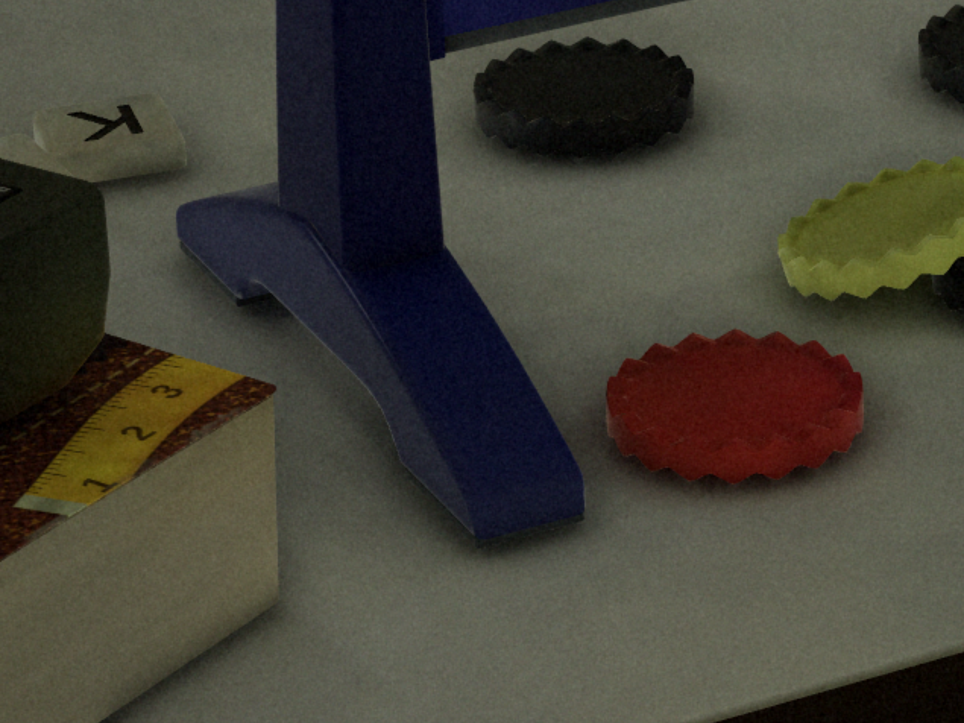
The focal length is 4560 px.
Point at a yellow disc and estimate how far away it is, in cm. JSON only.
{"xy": [934, 219], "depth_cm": 60.9}
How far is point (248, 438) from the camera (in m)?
0.530
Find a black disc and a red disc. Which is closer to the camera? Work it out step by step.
Black disc: at (535, 108), depth ≈ 66.4 cm
Red disc: at (819, 409), depth ≈ 57.3 cm
Depths: 57.3 < 66.4
Closer: red disc
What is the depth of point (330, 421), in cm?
58.7
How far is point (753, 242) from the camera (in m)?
0.631
